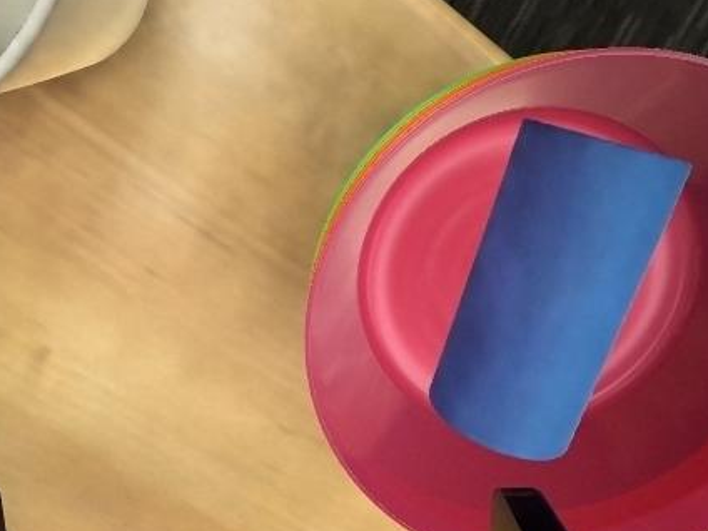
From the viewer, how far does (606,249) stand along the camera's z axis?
137 millimetres

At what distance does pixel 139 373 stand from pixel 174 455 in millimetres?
33

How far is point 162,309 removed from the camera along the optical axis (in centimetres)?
20.1

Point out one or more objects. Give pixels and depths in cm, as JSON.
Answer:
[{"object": "blue block", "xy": [538, 296], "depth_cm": 14.2}]

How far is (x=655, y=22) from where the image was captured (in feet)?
3.782

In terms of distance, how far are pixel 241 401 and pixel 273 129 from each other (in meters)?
0.091

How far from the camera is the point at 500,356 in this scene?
0.486ft

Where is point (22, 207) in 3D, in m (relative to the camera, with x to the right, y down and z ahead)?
(-0.101, -0.017, 0.189)

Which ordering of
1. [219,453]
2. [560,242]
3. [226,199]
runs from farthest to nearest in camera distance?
[219,453]
[226,199]
[560,242]

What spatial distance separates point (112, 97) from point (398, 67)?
8.3cm

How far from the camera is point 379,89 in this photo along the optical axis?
0.608ft

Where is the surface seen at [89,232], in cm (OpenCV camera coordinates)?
(-8.2, -1.0, 19.2)

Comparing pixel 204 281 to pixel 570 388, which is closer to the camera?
pixel 570 388

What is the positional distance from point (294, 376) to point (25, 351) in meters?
0.089

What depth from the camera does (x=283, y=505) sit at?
22.6 centimetres

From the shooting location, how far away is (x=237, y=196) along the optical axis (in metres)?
0.192

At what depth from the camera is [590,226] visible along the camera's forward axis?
0.136 m

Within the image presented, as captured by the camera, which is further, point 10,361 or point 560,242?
point 10,361
